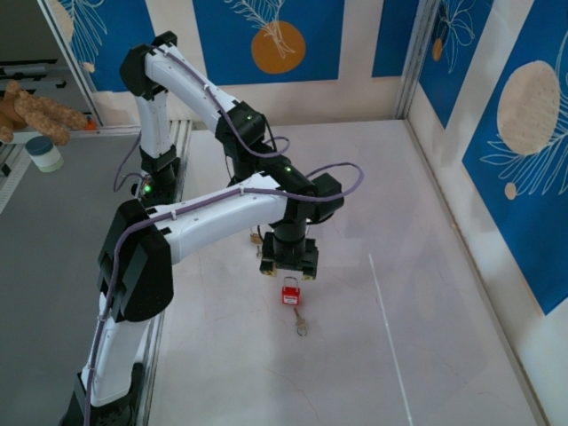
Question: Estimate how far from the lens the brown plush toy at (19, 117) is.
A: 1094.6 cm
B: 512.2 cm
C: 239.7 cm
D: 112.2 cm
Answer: D

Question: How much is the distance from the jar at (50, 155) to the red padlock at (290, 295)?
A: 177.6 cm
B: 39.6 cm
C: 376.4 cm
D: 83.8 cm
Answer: D

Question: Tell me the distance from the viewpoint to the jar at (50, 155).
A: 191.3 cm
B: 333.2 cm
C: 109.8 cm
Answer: C

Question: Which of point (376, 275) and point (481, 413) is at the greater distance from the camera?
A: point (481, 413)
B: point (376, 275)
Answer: B

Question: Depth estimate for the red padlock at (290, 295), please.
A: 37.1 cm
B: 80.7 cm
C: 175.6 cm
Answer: B

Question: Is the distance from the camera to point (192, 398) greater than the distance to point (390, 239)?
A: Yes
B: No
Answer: B

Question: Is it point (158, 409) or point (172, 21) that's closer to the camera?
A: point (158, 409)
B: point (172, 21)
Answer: A

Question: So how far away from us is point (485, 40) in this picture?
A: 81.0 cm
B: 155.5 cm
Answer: A

